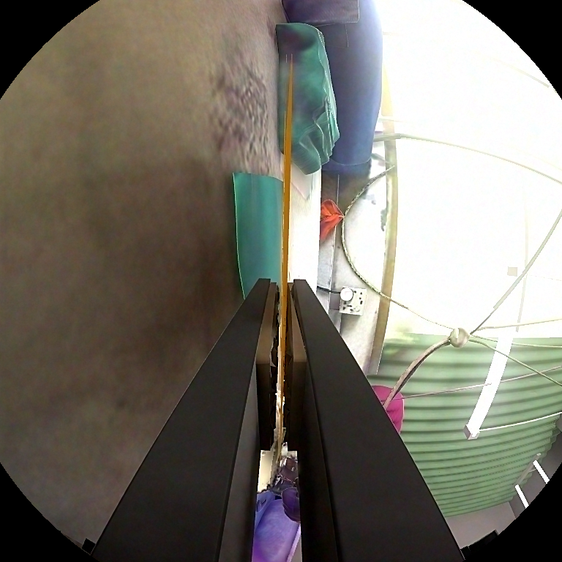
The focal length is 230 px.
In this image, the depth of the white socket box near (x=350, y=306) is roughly 0.746 m.
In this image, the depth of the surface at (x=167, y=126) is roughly 0.096 m.
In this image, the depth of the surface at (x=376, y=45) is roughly 0.316 m.
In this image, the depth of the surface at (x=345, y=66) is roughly 0.371 m.
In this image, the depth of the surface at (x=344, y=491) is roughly 0.012 m.
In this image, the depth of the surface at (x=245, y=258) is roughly 0.203 m.
